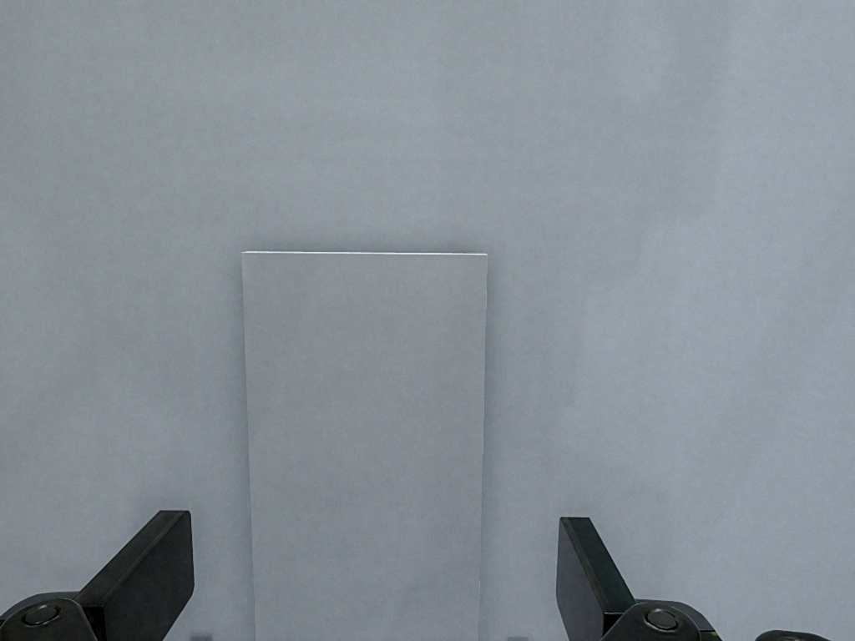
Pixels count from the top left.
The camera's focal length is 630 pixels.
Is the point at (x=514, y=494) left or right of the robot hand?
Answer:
Right, no doubt.
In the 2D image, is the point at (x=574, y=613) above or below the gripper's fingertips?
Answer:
The point at (x=574, y=613) appears below the gripper's fingertips in the 2D image.
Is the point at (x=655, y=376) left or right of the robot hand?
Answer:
Right, no doubt.
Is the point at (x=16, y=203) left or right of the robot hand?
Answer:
Left, no doubt.
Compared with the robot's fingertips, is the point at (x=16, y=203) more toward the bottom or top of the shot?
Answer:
The point at (x=16, y=203) is closer to the top edge than the robot's fingertips.
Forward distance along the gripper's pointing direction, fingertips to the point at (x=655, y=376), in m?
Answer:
0.020 metres more.
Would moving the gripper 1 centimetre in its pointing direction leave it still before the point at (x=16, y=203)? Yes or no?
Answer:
yes
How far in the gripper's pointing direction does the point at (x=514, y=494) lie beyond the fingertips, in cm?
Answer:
Looks like 2.0 centimetres.
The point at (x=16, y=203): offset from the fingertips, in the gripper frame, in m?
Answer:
Shift 0.098 metres to the left, 0.081 metres up and 0.020 metres forward.
